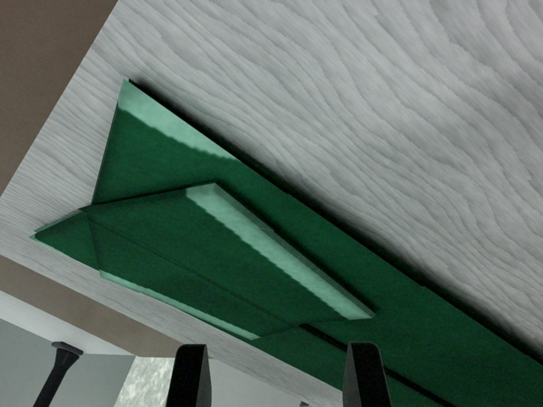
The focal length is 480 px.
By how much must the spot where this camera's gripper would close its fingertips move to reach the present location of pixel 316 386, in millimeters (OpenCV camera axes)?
(36, 112, 283)

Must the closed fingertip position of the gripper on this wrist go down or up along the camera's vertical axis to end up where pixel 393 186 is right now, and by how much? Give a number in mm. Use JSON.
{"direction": "up", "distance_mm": 44}

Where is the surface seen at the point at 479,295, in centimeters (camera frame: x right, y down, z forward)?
(8.2, 3.6, 19.1)

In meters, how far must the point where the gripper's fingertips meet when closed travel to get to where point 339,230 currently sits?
0.064

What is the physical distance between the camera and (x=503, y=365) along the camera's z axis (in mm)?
221

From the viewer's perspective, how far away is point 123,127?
0.150 metres

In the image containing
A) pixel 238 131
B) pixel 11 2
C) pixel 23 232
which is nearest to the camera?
pixel 238 131

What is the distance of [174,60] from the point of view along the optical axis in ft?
0.433

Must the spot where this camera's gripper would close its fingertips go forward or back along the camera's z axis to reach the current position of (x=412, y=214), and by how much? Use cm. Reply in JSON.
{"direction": "forward", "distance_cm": 4.4}

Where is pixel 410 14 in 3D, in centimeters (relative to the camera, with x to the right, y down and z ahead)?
(2.9, -3.9, 10.1)

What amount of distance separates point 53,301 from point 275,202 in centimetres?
79.0

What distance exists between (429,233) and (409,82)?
6.7 centimetres

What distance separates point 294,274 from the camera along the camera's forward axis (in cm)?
19.3

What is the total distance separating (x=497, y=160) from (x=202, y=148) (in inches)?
3.31

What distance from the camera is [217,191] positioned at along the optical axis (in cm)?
15.7

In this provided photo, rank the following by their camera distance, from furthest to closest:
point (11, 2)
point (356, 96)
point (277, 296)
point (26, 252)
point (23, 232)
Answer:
point (26, 252)
point (23, 232)
point (11, 2)
point (277, 296)
point (356, 96)

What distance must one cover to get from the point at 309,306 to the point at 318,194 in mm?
71

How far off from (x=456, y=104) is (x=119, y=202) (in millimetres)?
129

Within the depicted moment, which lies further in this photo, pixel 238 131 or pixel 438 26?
pixel 238 131

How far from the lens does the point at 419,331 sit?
0.707 ft

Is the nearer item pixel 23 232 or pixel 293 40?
pixel 293 40

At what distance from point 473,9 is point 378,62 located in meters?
0.023

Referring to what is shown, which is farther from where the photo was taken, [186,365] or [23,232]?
[23,232]

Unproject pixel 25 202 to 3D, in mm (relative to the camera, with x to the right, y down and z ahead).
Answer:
(-127, 0, 249)

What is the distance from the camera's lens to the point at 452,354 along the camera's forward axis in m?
0.227

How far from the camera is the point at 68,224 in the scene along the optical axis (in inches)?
9.09

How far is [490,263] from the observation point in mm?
170
